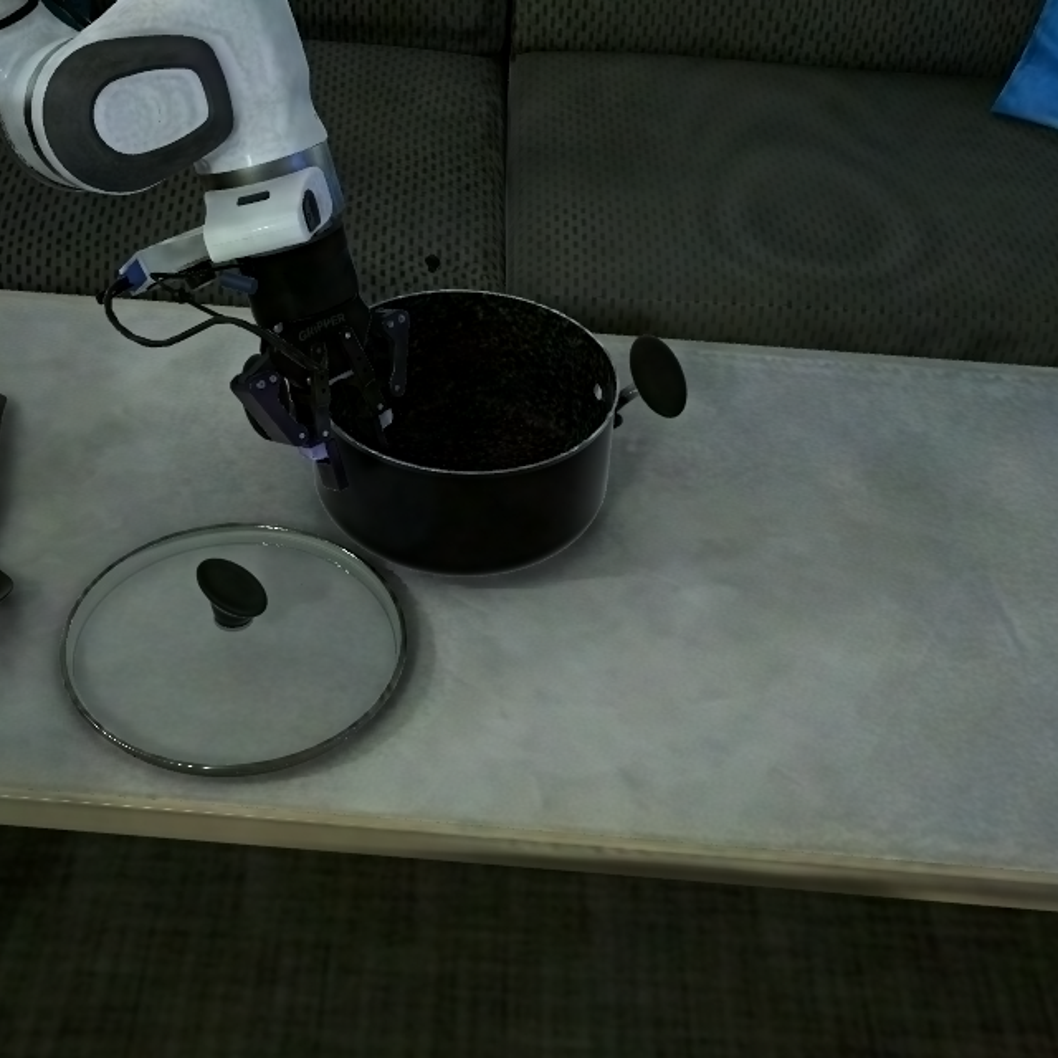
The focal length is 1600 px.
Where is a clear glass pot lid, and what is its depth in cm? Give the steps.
Pixel: (156, 663)
Endpoints: (59, 649), (406, 649)
Apparent size = 406 − 59 = 347 px
Real size ≈ 23.3 cm
Distance = focal length × real size / apparent size = 1600 × 23.3 / 347 = 107.4 cm
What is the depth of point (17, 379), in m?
1.32
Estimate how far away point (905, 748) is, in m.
1.06
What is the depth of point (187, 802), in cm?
100.1
